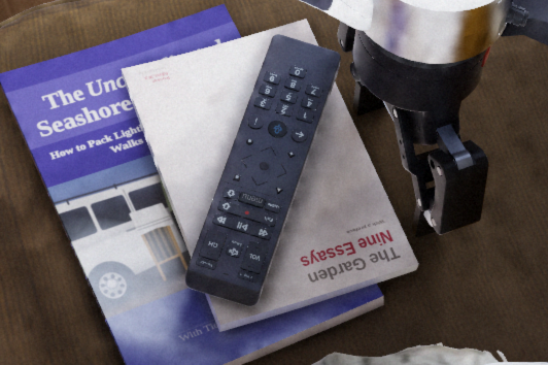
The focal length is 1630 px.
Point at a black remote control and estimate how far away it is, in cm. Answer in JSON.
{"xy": [232, 223], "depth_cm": 93.9}
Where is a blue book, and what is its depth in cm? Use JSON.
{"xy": [109, 166], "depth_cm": 98.2}
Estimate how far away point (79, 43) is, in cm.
105.6
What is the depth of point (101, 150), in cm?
98.7
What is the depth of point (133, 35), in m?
1.037
